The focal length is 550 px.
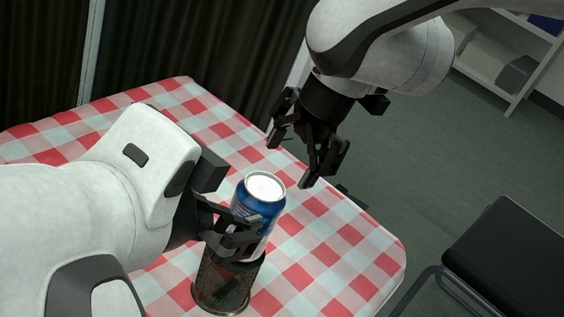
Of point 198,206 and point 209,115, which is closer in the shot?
point 198,206

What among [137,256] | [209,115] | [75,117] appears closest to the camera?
[137,256]

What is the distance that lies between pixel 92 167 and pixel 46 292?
10.4 centimetres

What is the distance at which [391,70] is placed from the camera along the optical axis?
1.968 ft

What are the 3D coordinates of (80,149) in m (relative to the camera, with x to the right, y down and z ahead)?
(-0.335, -0.016, 0.917)

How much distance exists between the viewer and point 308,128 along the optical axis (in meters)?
0.780

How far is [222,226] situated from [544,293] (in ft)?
4.013

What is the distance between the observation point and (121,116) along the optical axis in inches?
15.98

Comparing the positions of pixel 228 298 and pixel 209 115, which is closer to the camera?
pixel 228 298

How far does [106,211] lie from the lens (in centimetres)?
35.9

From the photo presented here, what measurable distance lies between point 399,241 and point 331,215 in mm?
148

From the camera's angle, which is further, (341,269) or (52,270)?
(341,269)

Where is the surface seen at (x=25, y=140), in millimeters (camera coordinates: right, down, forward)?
(-414, -30, 891)

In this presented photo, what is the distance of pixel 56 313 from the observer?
0.973 ft

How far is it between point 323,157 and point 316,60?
8.80 inches

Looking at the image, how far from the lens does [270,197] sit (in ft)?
2.178

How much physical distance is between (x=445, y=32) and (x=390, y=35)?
11.3 cm

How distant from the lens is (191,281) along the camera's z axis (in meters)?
0.783

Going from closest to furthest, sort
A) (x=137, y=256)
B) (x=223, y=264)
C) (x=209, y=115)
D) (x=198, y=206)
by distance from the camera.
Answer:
(x=137, y=256), (x=198, y=206), (x=223, y=264), (x=209, y=115)

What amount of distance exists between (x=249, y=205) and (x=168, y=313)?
0.675 ft

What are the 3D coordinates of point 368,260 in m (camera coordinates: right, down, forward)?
(0.147, 0.175, 0.944)

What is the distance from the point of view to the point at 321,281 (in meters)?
0.869

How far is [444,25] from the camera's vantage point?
634 millimetres
